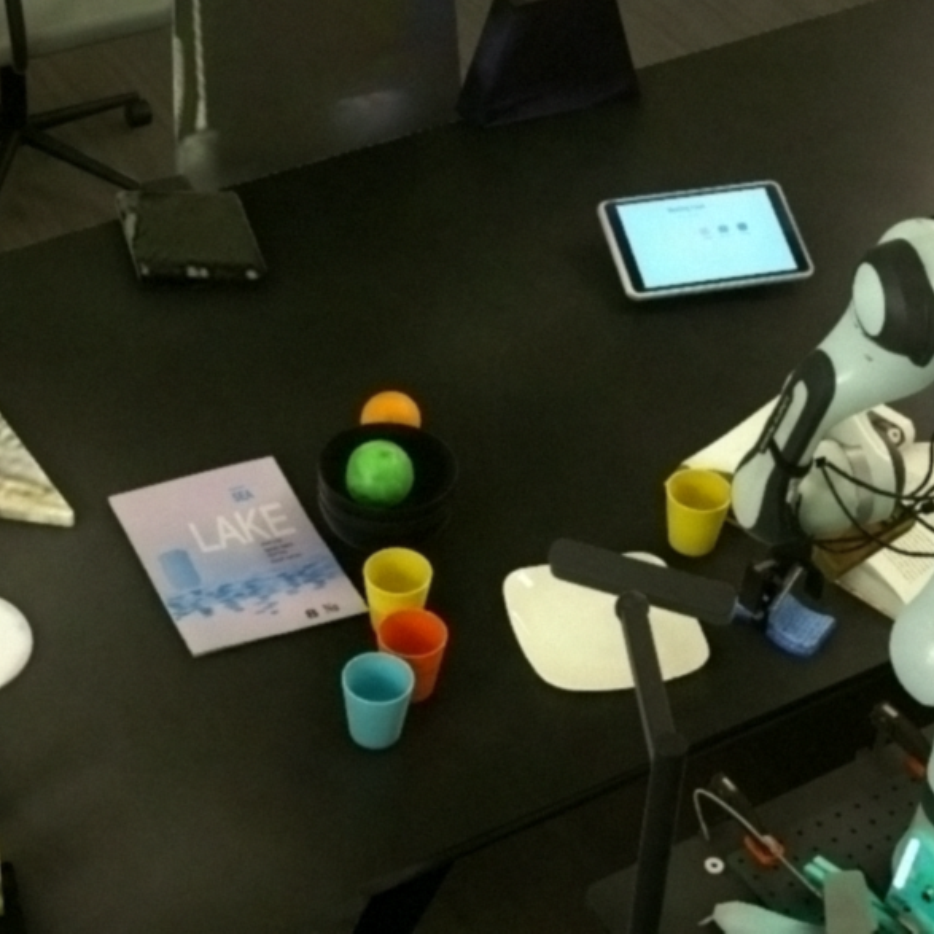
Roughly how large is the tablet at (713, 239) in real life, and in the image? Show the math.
True size ~ 26.9 cm
Opposite edges: (611, 252), (798, 229)
Apparent size = sqrt((798 - 611)**2 + (252 - 229)**2) = 188 px
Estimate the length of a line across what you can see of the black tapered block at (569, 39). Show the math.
True size ~ 23.0 cm
Opposite edges: (472, 59), (623, 29)
Apparent size = sqrt((623 - 472)**2 + (59 - 29)**2) = 154 px
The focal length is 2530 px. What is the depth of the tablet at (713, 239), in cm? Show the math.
Depth = focal length * true size / apparent size = 2530 * 26.9 / 188 = 362.0 cm
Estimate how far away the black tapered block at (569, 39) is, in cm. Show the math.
Depth = focal length * true size / apparent size = 2530 * 23.0 / 154 = 377.9 cm
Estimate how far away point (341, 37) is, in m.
3.875
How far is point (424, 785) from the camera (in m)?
2.709
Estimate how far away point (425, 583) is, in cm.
287.6
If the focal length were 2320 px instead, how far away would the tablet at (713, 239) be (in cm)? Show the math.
Depth = focal length * true size / apparent size = 2320 * 26.9 / 188 = 332.0 cm
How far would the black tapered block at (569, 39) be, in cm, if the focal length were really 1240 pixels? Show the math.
Depth = focal length * true size / apparent size = 1240 * 23.0 / 154 = 185.2 cm
